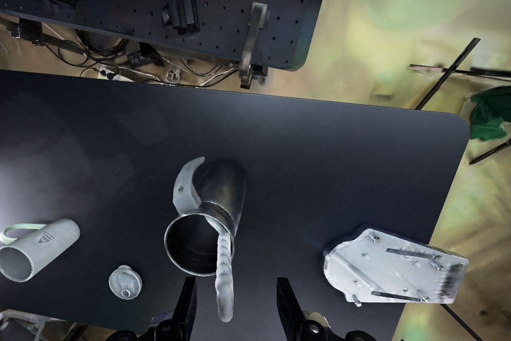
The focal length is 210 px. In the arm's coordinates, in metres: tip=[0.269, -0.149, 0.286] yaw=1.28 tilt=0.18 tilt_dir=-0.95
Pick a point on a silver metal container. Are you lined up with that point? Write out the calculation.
Silver metal container: pixel (200, 239)
Where the gripper would land: (247, 168)
Error right in the image ≈ -0.065 m
Error up in the image ≈ -0.068 m
Image right, in the arm's axes = (cos(yaw), sin(yaw)) = (cos(1.28), sin(1.28)) = (0.287, 0.958)
Image up, in the arm's axes = (-sin(yaw), cos(yaw)) = (-0.958, 0.287)
Move = error right * image right + error up * image up = -0.065 * (0.287, 0.958) + (-0.068) * (-0.958, 0.287) = (0.046, -0.082) m
Goal = tip + move = (0.269, -0.149) + (0.046, -0.082) = (0.315, -0.231) m
Distance to move = sqrt(0.046^2 + (-0.082)^2) = 0.094 m
Lined up (within 0.02 m)? 0.094 >= 0.02, so no
